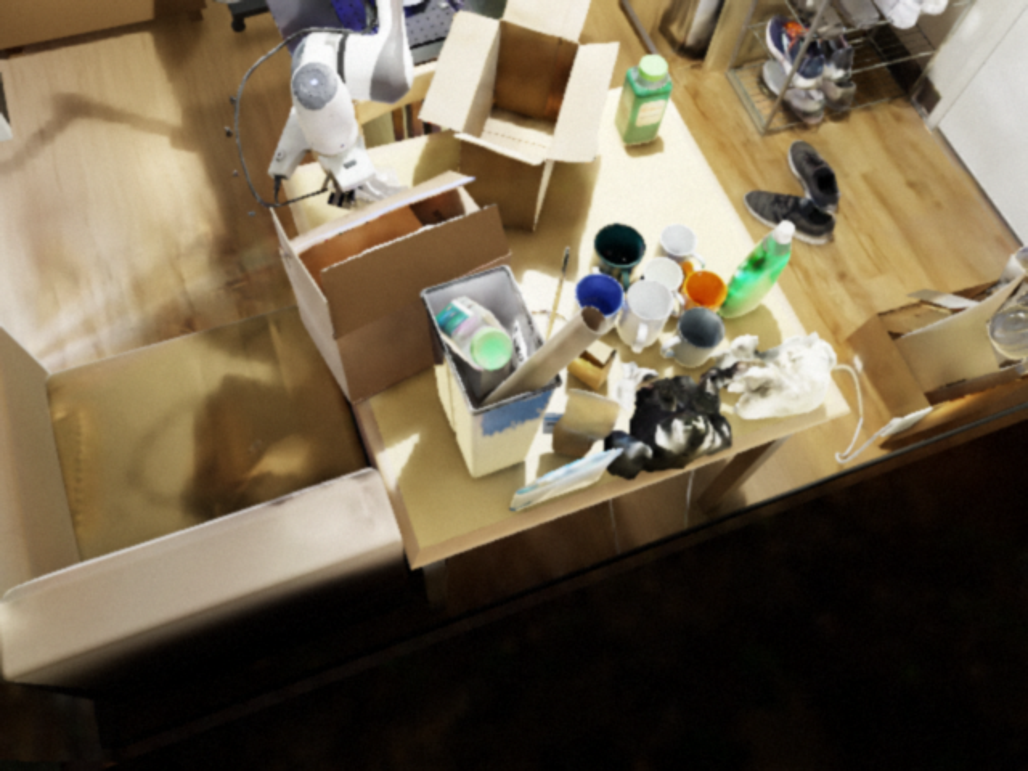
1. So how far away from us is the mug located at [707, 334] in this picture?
1.7 metres.
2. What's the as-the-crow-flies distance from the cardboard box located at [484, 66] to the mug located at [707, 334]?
0.7 metres.
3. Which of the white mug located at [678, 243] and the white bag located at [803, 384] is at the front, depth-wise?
The white bag.
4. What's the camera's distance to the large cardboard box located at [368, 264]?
1.3 metres.
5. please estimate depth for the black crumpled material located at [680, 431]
1.4 metres.
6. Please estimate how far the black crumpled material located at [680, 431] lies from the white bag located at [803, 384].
0.3 metres.
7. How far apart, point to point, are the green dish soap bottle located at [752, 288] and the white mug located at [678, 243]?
0.2 metres.
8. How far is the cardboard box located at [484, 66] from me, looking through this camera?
1.6 metres.
